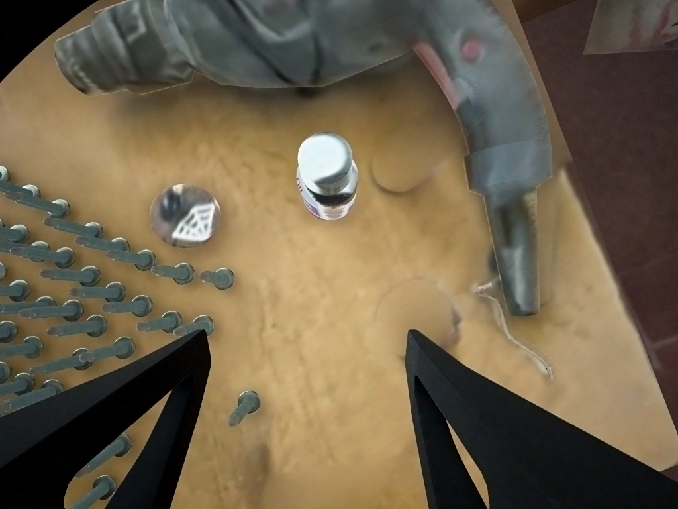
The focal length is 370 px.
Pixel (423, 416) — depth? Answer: Roughly 103 mm
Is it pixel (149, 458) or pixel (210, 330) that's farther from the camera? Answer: Pixel (210, 330)
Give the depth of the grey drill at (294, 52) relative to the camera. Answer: Roughly 200 mm
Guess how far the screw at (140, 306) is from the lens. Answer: Roughly 226 mm
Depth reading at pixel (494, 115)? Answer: Roughly 204 mm
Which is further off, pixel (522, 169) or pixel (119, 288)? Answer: Pixel (119, 288)
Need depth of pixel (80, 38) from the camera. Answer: Roughly 204 mm
